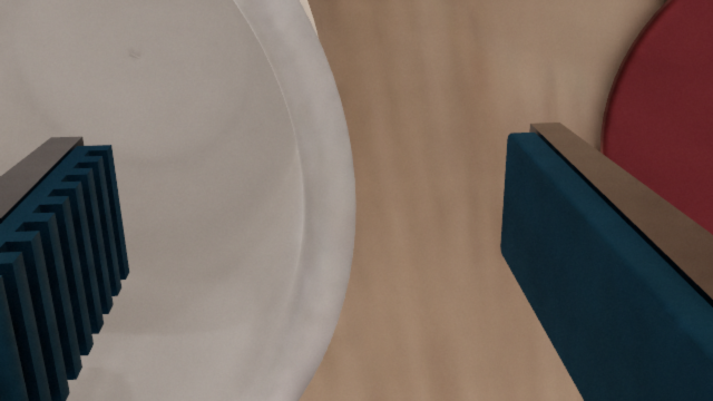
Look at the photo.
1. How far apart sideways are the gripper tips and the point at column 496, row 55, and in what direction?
right 0.046 m
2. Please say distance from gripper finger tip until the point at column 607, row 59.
0.123 m
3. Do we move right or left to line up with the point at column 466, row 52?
right
